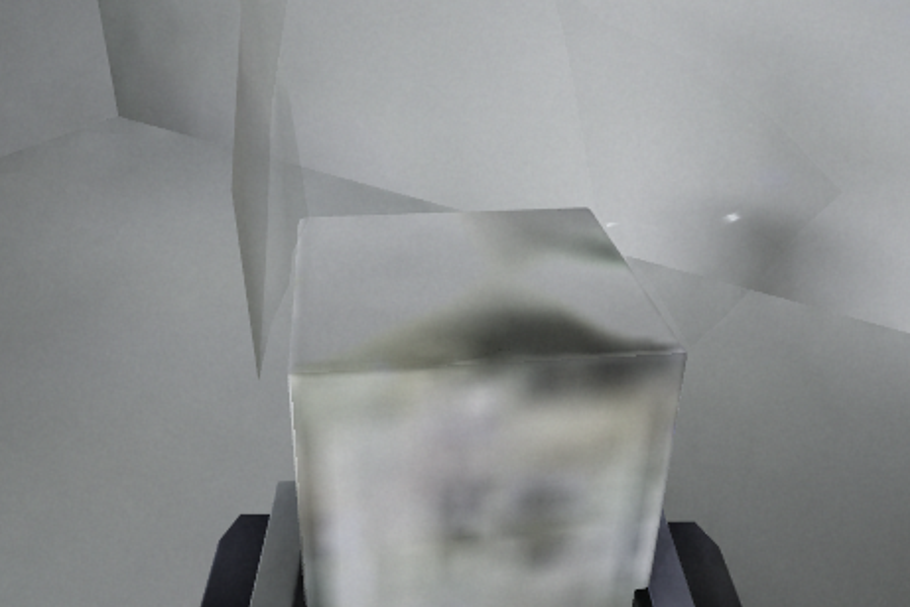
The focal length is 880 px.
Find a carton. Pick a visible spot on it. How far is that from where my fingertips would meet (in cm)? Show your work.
Where the fingertips would meet: at (464, 522), depth ≈ 12.5 cm
Carton: at (513, 485), depth ≈ 9.3 cm
Forward = object depth − fingertip depth = 9.3 − 12.5 = -3.2 cm
Right of the fingertips ≈ 0.4 cm
Down from the fingertips ≈ -1.2 cm
Total distance = √(forward² + right² + down²) = √((-3.2)² + 0.4² + (-1.2)²) = 3.4 cm
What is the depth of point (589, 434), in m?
0.091
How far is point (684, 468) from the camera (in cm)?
24.8
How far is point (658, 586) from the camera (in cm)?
10.2
